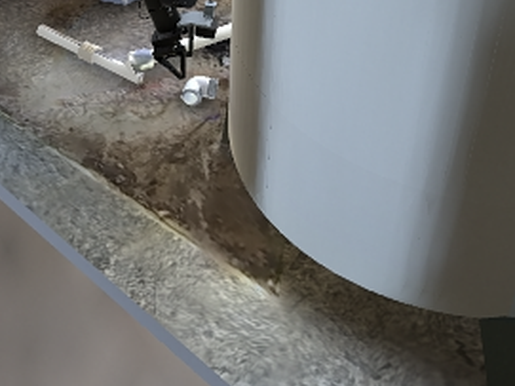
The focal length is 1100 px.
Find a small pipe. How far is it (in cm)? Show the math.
Location: (137, 65)
Edges: (100, 66), (153, 66)
Apparent size = 153 - 100 = 53 px
Actual size ≈ 11.5 cm
Distance = focal length × actual size / apparent size = 1100 × 11.5 / 53 = 238.7 cm
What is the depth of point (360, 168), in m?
1.546
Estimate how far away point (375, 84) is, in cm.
143.8
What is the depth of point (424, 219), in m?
1.545
